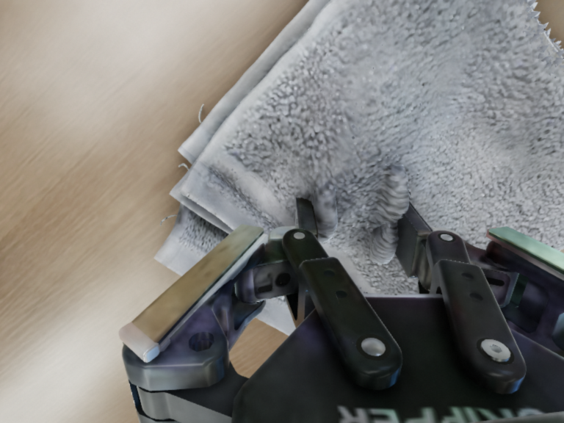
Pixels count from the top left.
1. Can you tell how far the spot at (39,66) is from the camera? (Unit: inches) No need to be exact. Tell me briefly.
6in from the camera.
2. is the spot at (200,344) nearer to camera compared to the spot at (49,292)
Yes
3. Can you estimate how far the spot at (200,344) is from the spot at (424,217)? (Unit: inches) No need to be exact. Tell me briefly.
My estimate is 5in.
